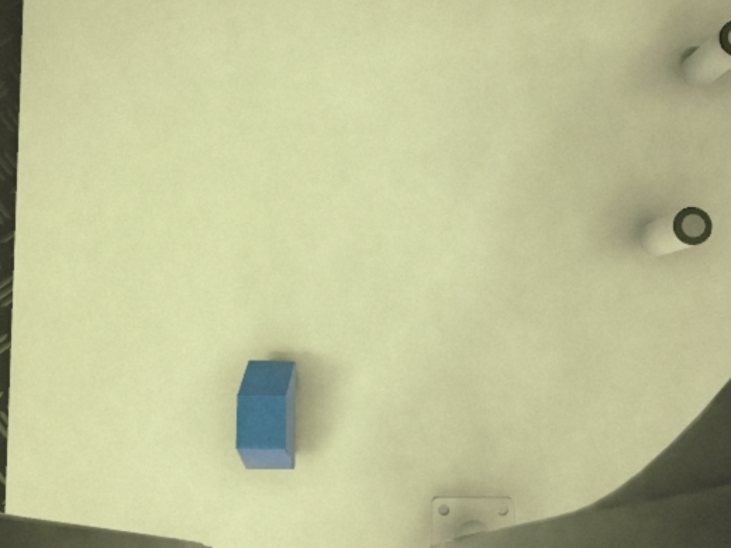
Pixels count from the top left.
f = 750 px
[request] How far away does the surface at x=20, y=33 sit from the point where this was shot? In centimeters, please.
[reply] 17.9 cm or so.
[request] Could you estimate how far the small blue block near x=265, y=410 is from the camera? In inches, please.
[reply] That's 5.4 in.
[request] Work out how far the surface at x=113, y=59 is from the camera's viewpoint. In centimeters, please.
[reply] It's about 17.1 cm away.
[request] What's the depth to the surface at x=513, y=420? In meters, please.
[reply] Approximately 0.163 m.
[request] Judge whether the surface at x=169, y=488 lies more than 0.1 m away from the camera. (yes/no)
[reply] yes
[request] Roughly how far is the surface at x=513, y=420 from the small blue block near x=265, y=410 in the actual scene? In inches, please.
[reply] About 2.3 in.
